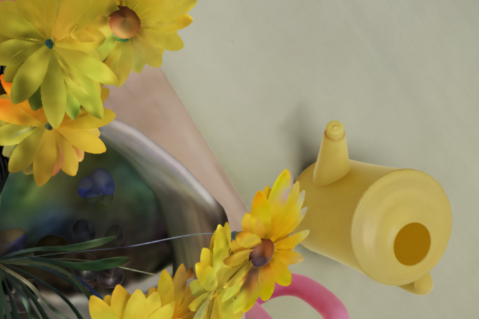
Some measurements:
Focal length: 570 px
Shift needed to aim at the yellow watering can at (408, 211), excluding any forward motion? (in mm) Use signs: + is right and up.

202, -96

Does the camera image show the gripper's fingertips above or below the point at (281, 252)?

above

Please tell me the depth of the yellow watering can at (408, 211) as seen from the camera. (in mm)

458

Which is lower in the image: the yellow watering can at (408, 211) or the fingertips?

the yellow watering can at (408, 211)

